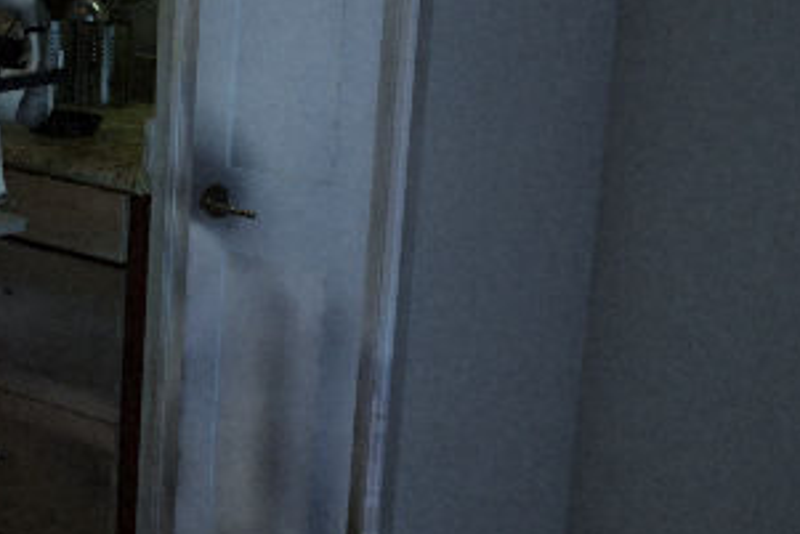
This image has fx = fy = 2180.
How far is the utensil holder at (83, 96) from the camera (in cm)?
467.7
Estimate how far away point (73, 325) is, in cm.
414.1
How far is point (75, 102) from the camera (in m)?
4.666
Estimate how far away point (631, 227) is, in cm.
407.6
